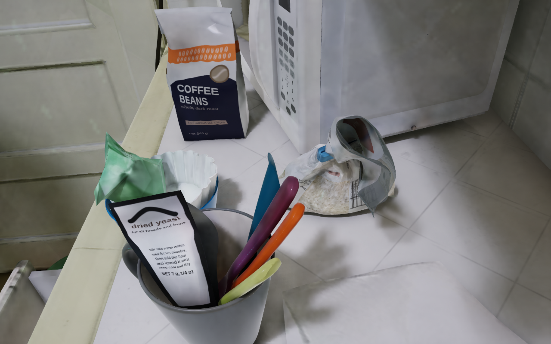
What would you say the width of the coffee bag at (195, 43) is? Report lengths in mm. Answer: 105 millimeters
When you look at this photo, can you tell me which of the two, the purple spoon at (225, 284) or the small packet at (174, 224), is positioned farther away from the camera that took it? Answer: the purple spoon
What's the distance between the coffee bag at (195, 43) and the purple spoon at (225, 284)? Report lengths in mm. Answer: 330 millimeters
